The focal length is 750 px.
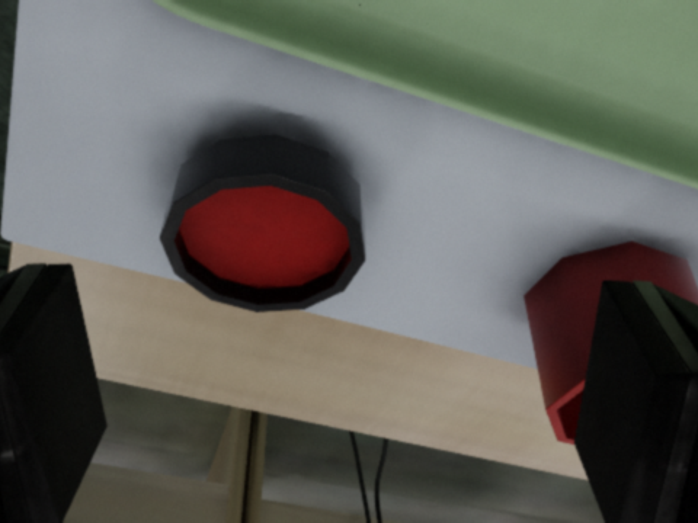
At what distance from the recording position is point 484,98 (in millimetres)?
163

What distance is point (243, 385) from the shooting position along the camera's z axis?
0.32 metres

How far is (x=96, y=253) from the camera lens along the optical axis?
0.721ft

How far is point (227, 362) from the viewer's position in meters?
0.30

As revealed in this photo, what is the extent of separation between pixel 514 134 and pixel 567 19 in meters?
0.04

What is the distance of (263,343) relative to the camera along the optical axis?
0.963 feet

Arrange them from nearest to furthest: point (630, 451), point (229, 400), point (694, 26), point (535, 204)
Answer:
point (630, 451) → point (694, 26) → point (535, 204) → point (229, 400)

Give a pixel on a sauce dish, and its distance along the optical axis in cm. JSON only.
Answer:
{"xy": [246, 218], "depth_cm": 18.8}

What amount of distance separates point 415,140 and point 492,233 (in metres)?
0.04

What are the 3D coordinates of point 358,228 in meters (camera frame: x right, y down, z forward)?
(0.002, -0.008, 0.182)

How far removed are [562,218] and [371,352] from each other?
112 millimetres

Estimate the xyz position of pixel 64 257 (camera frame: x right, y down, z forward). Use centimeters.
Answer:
(-9.7, -0.1, 25.6)

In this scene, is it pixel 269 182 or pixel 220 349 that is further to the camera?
pixel 220 349

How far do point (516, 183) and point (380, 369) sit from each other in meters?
0.13

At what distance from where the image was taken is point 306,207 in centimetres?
18.5

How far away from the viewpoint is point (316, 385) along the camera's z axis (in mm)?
317

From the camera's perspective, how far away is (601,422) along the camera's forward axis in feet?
0.31

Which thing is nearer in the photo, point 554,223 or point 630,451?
point 630,451
